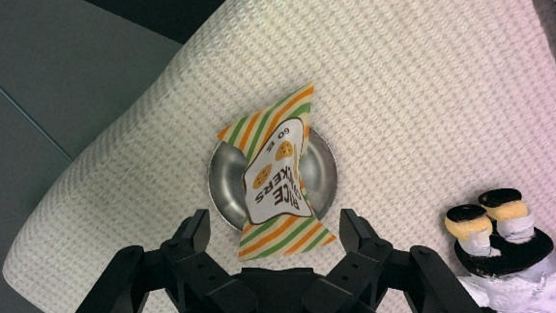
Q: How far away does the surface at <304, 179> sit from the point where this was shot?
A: 0.300 m.
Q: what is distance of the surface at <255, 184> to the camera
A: 0.250 m.
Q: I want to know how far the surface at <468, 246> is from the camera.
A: 0.295 m.
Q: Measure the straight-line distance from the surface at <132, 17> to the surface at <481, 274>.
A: 0.539 m.
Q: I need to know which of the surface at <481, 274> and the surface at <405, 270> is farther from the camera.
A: The surface at <481, 274>.
